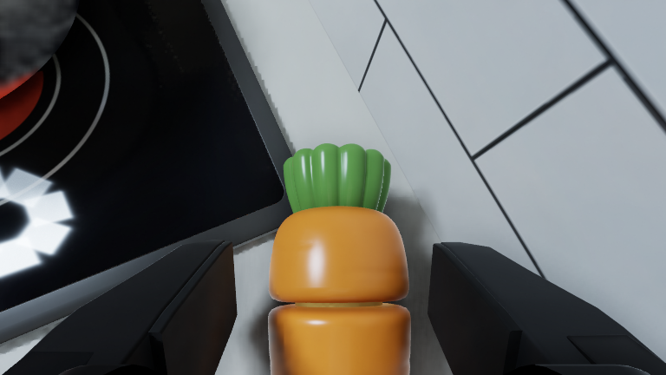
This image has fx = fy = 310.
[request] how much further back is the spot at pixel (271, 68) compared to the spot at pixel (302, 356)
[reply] 2.4 inches
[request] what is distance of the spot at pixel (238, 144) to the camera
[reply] 4.2 inches
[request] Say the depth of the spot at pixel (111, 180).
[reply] 3.8 inches
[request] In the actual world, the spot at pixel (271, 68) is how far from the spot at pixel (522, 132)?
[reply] 3.7 inches
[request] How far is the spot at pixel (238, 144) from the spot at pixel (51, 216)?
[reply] 2.3 inches
